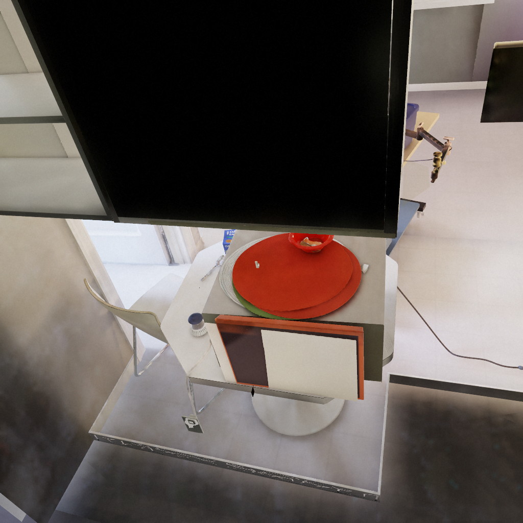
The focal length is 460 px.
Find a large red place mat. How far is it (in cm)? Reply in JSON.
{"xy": [282, 267], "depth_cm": 149.7}
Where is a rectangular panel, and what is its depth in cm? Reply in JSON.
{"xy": [302, 374], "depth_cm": 142.2}
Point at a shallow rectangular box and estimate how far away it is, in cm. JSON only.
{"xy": [229, 328], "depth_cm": 134.8}
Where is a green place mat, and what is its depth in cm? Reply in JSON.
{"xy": [258, 312], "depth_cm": 136.6}
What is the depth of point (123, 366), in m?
2.49
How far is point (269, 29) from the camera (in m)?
0.76
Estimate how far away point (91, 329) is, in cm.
220.6
